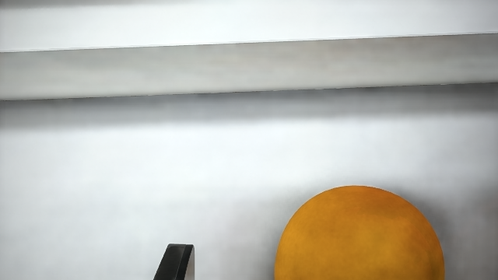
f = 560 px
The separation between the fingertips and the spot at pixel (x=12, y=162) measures 0.132 metres.
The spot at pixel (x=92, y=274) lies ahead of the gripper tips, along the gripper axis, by 0.041 metres.
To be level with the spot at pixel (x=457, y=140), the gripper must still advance 0.054 metres.
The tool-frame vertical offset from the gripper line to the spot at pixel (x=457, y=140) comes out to 0.024 metres up.
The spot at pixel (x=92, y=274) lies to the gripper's left.
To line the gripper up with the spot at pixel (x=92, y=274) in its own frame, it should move 0.089 metres left and 0.026 metres down.
